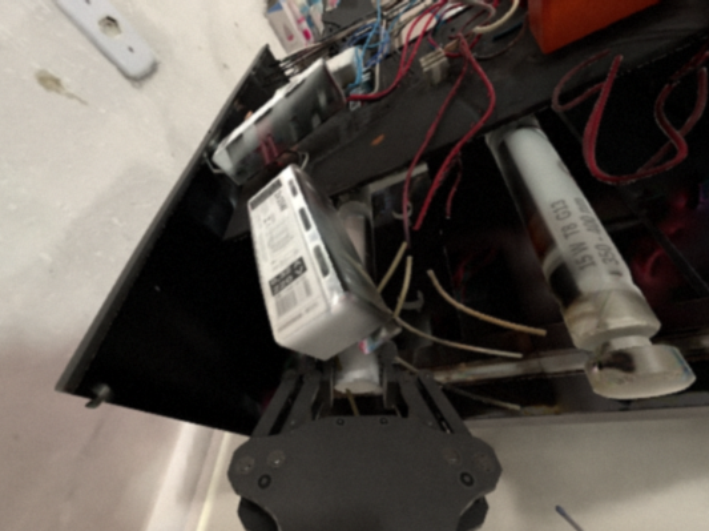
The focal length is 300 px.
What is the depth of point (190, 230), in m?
0.224
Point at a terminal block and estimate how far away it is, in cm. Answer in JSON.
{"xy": [432, 67], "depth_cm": 20.6}
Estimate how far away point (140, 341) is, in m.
0.172
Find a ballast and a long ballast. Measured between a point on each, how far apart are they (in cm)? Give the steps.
Ballast: at (269, 123), depth ~ 22.0 cm
Long ballast: at (294, 272), depth ~ 12.6 cm
Gap in the image plane ~ 11.2 cm
Depth gap = 22.0 - 12.6 = 9.4 cm
Straight-line distance = sqrt(gap in the image plane**2 + depth gap**2) = sqrt(11.2**2 + 9.4**2) = 14.6 cm
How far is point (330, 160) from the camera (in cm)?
23.3
